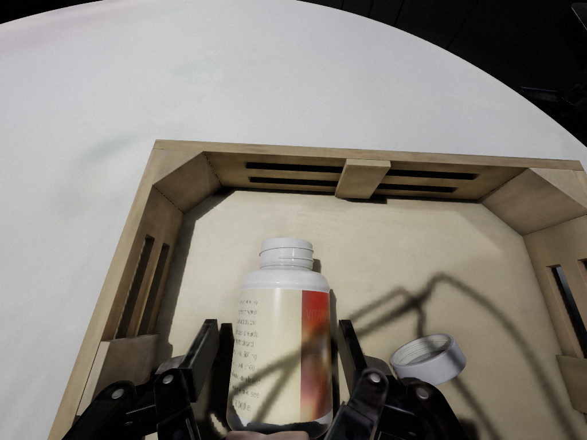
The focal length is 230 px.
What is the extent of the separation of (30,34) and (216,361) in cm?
45.7

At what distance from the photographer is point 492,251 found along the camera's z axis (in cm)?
18.3

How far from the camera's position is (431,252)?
182 millimetres

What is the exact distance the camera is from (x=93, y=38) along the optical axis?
28.7cm

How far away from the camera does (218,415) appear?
0.464 ft

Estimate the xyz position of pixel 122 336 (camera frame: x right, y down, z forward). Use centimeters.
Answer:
(-9.8, 6.7, 13.1)

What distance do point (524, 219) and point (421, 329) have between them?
12.0 cm

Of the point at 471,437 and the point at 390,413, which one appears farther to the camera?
the point at 471,437

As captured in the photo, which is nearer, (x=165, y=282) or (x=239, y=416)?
(x=239, y=416)

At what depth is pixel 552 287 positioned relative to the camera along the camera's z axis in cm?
16.4

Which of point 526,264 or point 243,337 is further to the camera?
point 526,264

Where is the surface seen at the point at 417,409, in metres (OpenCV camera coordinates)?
(0.049, 0.075, 0.091)

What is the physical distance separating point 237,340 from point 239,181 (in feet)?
0.402

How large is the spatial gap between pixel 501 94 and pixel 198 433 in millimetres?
384

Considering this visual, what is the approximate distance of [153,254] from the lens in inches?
6.04

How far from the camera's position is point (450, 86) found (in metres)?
0.260

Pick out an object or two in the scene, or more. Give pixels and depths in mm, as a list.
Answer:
- bottle [295,296]: 117 mm
- white cap [434,366]: 120 mm

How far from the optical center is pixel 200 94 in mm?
251
